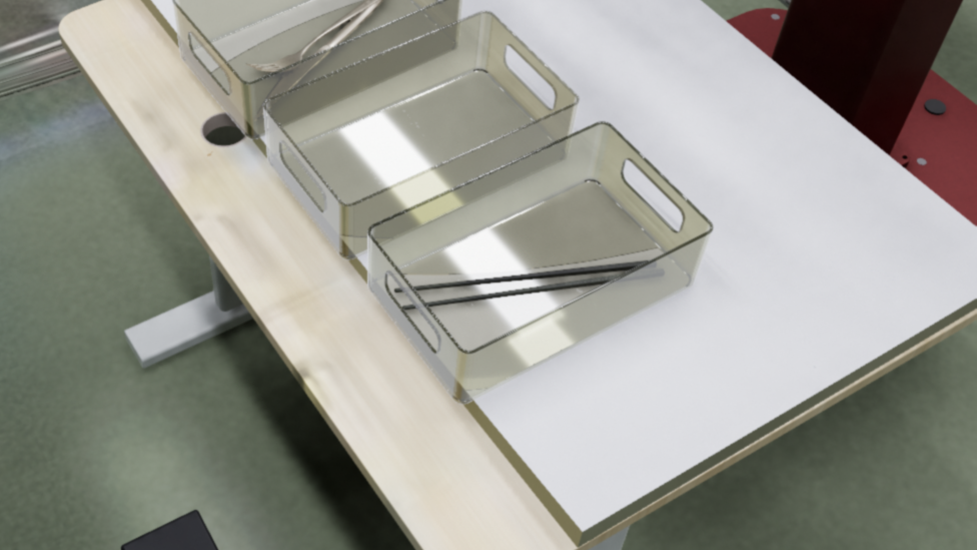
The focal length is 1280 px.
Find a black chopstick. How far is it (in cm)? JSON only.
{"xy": [611, 267], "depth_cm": 114.3}
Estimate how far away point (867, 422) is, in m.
1.802
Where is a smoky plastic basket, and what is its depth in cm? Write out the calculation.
Location: (582, 180)
Edges: (396, 326), (671, 183)
Apparent span = √((671 - 396)² + (326 - 183)²) = 310 px
True span ≈ 27.5 cm
Depth = focal length · true span / apparent span = 1280 · 27.5 / 310 = 113.5 cm
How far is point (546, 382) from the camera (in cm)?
107.3
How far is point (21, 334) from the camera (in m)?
1.874
